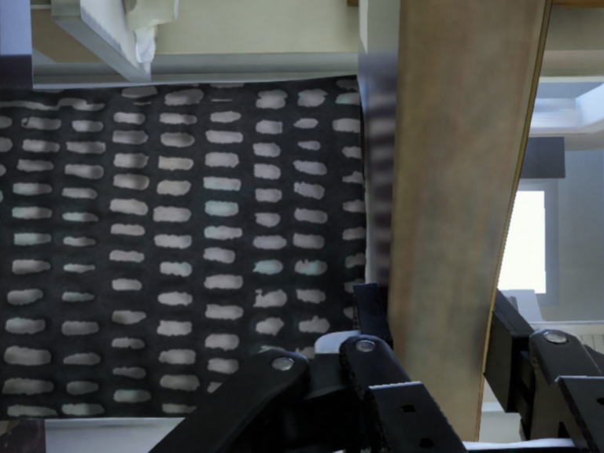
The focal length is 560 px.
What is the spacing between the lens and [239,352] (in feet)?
0.601

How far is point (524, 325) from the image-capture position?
13.5cm

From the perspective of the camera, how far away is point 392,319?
0.141 metres

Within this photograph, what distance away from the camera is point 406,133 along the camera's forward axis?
0.118 metres

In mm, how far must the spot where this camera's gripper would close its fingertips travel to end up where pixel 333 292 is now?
32

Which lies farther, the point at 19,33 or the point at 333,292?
the point at 19,33

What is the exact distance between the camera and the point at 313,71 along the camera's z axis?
135.4 cm

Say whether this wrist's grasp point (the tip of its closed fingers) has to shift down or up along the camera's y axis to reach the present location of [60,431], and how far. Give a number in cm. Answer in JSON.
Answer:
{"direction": "down", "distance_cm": 49.2}

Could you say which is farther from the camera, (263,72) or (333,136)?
(263,72)

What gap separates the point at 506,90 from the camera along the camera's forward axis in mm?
116

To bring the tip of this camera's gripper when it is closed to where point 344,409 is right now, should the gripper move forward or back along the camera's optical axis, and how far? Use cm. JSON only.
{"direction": "back", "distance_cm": 5.1}

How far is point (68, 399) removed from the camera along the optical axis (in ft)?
0.613

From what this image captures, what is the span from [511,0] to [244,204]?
0.357ft

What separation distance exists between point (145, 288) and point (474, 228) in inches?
4.35

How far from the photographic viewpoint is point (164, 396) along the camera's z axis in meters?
0.185

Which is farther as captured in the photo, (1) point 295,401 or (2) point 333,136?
(2) point 333,136

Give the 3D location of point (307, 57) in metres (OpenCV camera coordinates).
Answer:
(0.012, -0.376, 1.241)

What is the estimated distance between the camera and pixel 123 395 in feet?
0.608

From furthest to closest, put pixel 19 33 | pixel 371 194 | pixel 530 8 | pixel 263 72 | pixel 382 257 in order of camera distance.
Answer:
pixel 263 72 → pixel 19 33 → pixel 371 194 → pixel 382 257 → pixel 530 8

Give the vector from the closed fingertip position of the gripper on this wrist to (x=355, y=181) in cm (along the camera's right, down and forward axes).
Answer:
(-1.8, -4.2, 2.1)

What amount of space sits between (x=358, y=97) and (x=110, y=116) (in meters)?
0.086

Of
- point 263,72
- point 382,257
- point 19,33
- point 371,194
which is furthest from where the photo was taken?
point 263,72

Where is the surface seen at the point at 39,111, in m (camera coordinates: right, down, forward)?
(-0.091, -0.040, 0.199)

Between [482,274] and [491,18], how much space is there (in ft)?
0.199

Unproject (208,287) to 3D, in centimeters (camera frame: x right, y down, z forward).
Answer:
(-3.1, 2.0, 18.7)

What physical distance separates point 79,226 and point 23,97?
0.165 ft

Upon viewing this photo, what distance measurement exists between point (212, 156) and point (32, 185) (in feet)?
0.202
